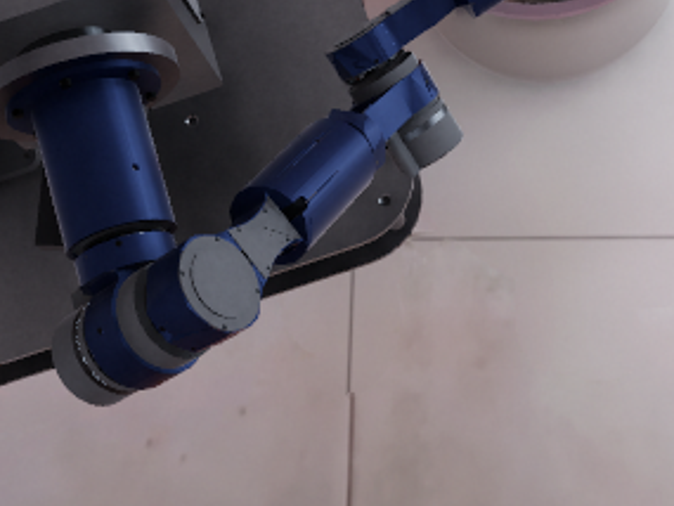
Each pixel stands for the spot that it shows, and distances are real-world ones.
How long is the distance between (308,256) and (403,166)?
0.249m

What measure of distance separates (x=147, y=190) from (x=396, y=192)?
17.31 inches

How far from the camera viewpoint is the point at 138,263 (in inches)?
48.55

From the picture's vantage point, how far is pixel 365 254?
5.653 feet

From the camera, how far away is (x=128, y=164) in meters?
1.249

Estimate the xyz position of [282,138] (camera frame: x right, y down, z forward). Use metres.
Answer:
(-0.052, -0.110, 1.673)

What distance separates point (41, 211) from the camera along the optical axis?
52.39 inches

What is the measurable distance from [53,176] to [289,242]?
0.582ft

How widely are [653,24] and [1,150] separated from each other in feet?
2.480

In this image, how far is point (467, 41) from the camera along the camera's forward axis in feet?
6.325

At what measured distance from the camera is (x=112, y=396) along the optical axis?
1.267m

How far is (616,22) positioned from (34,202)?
2.088 feet

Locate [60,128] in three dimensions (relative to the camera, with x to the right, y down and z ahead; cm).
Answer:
(-19.9, -8.9, 125.6)

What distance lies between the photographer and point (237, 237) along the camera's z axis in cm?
122.6

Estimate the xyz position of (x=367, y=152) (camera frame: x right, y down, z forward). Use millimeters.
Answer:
(24, -77, 1339)

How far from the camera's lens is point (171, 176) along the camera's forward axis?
1.681 m

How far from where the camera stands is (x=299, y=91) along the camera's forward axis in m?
1.681

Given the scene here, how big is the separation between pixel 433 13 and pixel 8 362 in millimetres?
608
